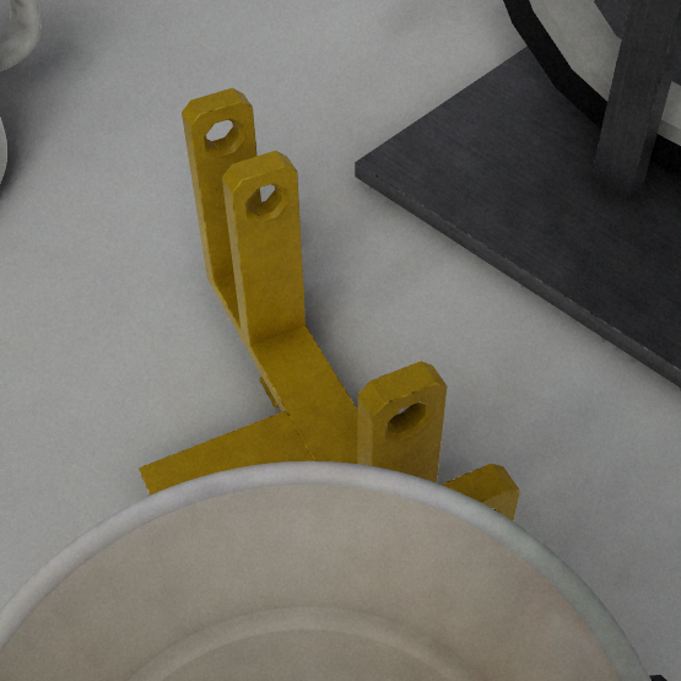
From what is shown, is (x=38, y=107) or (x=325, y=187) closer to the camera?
(x=325, y=187)

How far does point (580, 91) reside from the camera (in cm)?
38.1

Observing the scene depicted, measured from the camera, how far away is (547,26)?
1.233ft

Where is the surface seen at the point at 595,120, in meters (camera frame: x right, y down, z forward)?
(0.091, -0.078, 0.384)

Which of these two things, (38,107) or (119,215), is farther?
(38,107)

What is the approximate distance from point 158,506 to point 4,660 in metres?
0.023

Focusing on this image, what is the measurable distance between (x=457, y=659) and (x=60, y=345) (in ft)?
0.750

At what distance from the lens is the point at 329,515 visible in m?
0.128

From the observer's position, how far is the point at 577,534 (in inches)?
11.51

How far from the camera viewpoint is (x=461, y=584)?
0.421 ft

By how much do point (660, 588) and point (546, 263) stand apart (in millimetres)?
113

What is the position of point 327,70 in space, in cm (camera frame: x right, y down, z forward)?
(-0.5, -10.7, 43.0)

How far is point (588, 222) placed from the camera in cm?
35.9

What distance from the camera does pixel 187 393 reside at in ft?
1.067

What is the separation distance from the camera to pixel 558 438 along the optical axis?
313 mm

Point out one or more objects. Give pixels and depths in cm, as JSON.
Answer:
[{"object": "yellow bracket", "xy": [250, 257], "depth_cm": 28.6}]

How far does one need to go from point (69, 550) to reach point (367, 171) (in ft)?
0.908

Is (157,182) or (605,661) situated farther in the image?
(157,182)
